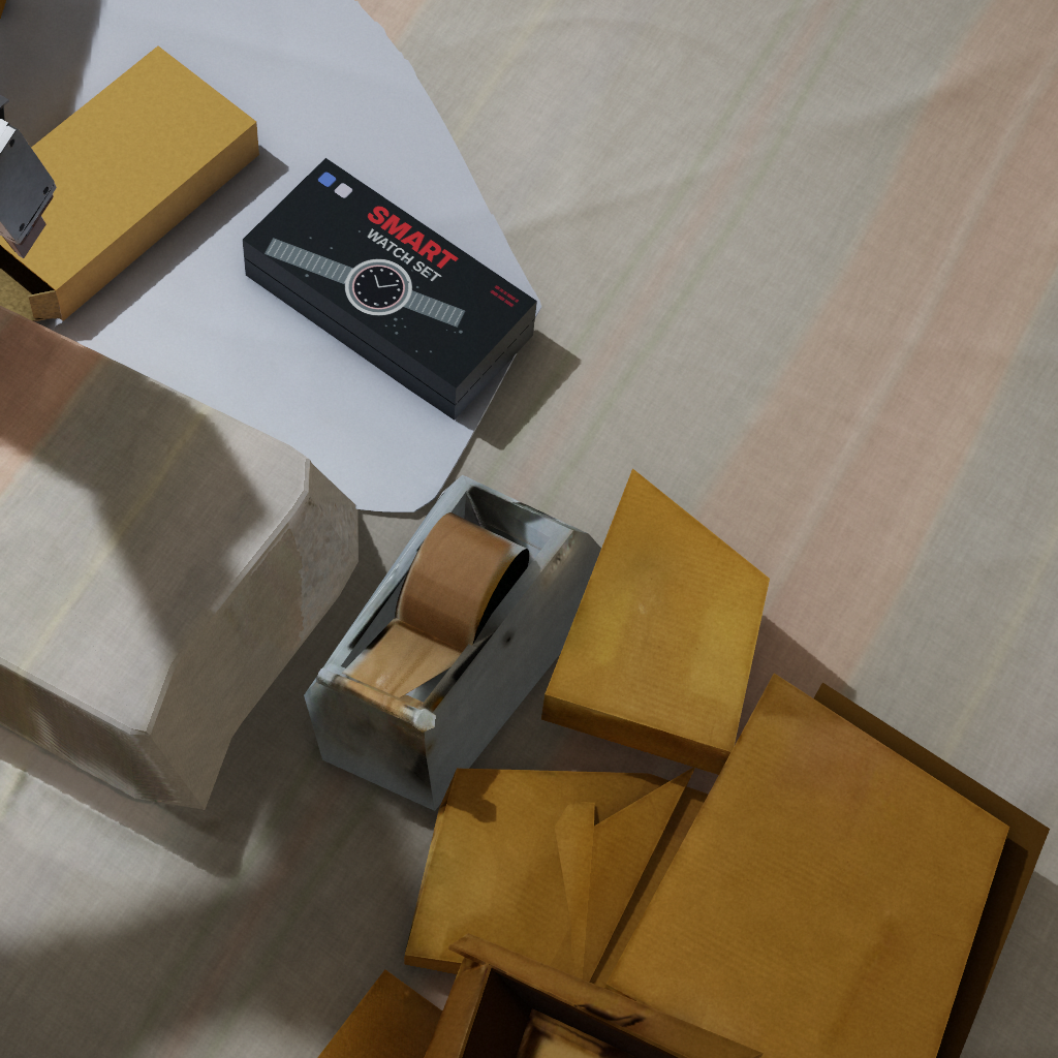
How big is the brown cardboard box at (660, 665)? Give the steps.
Real size ≈ 15.0 cm
Opposite edges: (629, 746), (712, 532)
Apparent size = √((712 - 629)² + (746 - 532)²) = 230 px
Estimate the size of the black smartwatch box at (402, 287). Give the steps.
Real size ≈ 19.5 cm
Opposite edges: (280, 202), (500, 355)
Apparent size = √((500 - 280)² + (355 - 202)²) = 268 px
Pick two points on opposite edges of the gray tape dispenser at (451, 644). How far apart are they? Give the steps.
Real size ≈ 20.7 cm
Opposite edges: (360, 777), (542, 512)
Apparent size = √((542 - 360)² + (777 - 512)²) = 321 px
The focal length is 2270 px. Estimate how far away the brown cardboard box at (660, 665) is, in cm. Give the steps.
Distance = focal length · real size / apparent size = 2270 · 15.0 / 230 = 148.0 cm
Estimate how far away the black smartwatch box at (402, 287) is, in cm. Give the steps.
Distance = focal length · real size / apparent size = 2270 · 19.5 / 268 = 165.2 cm
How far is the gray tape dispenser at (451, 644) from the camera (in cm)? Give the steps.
Distance = focal length · real size / apparent size = 2270 · 20.7 / 321 = 146.4 cm
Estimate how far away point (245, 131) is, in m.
1.634
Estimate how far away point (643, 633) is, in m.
1.433
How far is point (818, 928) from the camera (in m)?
1.348
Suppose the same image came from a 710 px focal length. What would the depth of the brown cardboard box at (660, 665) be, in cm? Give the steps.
Distance = focal length · real size / apparent size = 710 · 15.0 / 230 = 46.3 cm
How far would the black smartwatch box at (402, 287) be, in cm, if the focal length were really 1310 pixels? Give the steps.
Distance = focal length · real size / apparent size = 1310 · 19.5 / 268 = 95.3 cm
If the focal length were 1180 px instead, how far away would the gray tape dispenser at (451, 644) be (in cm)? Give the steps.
Distance = focal length · real size / apparent size = 1180 · 20.7 / 321 = 76.1 cm
